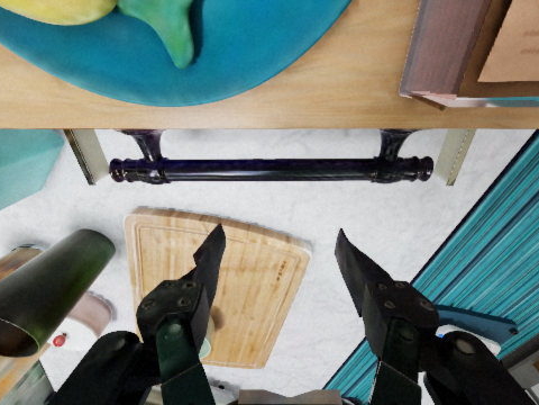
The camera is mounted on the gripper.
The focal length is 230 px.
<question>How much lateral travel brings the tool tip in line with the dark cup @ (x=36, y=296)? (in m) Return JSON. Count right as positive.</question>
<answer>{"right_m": -0.290}</answer>
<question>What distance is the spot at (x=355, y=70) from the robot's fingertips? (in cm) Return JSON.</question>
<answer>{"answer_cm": 11.8}</answer>
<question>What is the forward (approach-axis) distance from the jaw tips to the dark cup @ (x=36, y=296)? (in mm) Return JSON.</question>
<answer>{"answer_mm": 50}</answer>
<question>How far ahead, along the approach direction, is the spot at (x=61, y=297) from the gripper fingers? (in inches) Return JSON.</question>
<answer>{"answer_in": 2.5}</answer>
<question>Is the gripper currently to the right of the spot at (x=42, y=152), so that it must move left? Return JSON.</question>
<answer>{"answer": true}</answer>
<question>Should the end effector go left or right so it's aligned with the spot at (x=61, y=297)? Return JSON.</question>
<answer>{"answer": "left"}</answer>
